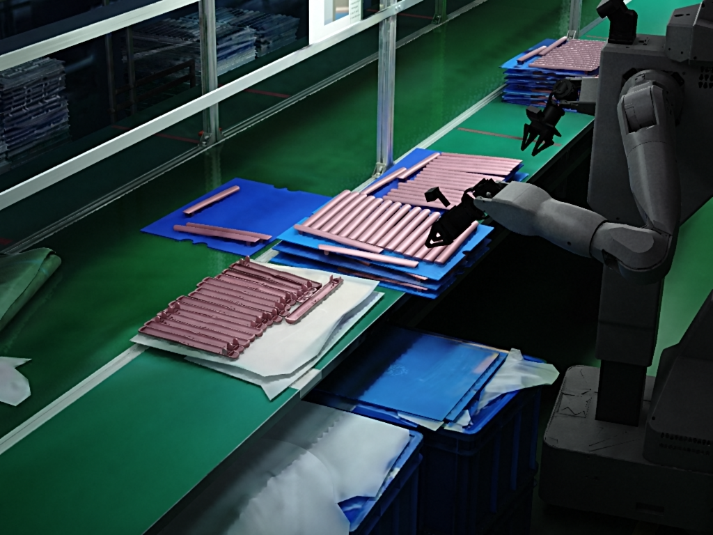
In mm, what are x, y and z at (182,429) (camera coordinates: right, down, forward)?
(-361, 336, 2633)

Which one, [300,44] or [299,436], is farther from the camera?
[300,44]

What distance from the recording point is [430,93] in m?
4.859

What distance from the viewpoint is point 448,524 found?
3050 mm

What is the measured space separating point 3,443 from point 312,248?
1105 millimetres

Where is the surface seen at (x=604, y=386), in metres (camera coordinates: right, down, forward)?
(0.703, 0.337, 3.597)

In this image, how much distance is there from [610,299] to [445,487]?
78.3 cm

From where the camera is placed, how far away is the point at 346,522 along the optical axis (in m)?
2.581

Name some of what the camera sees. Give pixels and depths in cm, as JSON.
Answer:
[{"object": "thin white sheets", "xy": [333, 439], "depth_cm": 285.2}, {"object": "pink plastic casing", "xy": [322, 290], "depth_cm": 317.9}]

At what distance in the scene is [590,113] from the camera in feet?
12.704

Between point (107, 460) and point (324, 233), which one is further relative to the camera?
point (324, 233)

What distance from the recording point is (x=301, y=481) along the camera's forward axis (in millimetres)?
2688

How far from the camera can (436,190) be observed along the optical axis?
124.69 inches

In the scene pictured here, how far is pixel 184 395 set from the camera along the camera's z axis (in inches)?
108.66

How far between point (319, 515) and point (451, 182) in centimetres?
151.2

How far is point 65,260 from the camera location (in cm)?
341.1

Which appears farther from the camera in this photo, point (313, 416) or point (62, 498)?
point (313, 416)

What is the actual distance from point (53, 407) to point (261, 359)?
1.533ft
